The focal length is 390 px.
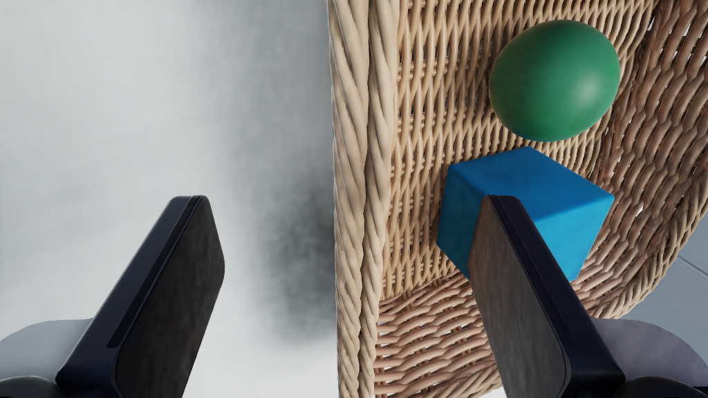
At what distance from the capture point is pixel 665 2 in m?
0.180

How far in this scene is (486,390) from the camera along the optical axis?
0.201 m

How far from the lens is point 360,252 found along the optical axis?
110 millimetres

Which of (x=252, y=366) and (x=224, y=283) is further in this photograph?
(x=252, y=366)

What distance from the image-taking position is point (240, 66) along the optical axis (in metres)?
0.131

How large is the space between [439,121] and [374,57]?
0.301 feet

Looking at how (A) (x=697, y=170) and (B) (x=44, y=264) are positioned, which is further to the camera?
(A) (x=697, y=170)

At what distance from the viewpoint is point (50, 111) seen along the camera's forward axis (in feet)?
0.380

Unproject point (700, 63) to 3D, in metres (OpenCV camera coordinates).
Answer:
(0.155, -0.061, 0.176)

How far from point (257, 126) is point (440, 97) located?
0.246ft

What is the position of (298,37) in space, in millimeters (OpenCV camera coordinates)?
(-19, -55, 133)

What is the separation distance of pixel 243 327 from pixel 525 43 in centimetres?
17.8

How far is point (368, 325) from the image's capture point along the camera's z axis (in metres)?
0.131

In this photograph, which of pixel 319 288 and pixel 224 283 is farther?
pixel 319 288

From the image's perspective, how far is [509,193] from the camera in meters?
0.163

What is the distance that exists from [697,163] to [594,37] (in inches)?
4.55

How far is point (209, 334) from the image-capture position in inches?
7.56
